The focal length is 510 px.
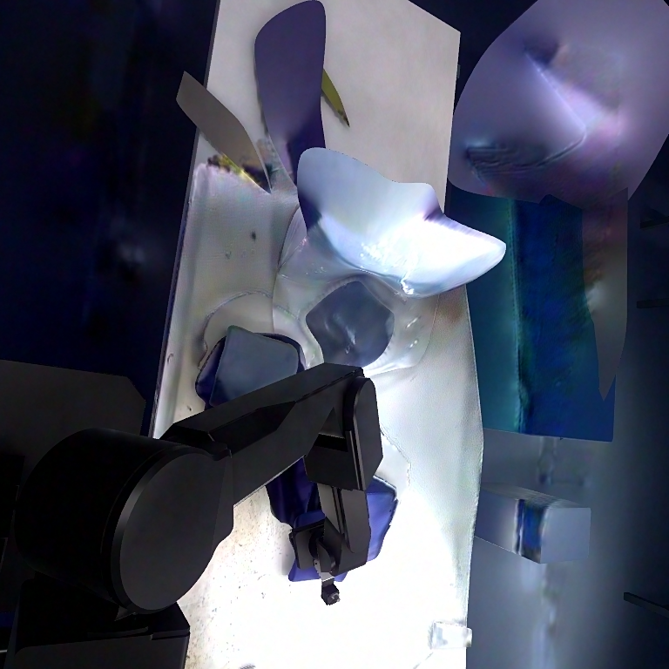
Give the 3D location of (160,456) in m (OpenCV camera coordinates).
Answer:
(-0.126, 0.089, 0.367)

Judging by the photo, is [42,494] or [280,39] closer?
[42,494]

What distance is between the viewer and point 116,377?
4.539 feet

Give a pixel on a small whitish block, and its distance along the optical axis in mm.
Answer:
(442,631), 1269 mm

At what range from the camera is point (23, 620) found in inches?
13.93

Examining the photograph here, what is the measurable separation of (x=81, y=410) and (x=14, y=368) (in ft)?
0.62

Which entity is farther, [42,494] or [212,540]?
[212,540]

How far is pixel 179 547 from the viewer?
0.38 metres

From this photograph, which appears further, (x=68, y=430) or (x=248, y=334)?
(x=68, y=430)

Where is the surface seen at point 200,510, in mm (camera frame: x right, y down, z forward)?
(-106, 140, 403)

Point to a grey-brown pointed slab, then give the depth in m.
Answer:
(193, 104), 1.014 m

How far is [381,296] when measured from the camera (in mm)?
1224

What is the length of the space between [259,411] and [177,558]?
177 millimetres

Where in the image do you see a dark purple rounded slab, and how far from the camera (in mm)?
(302, 59), 1121 mm

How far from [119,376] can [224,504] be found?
107.8 centimetres

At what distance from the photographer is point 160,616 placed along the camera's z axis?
0.39 m

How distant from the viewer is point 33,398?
4.214 ft

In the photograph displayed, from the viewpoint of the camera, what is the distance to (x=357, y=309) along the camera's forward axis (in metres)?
1.17

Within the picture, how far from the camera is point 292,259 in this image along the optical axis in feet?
3.47

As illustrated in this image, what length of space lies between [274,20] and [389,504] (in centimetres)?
111.9
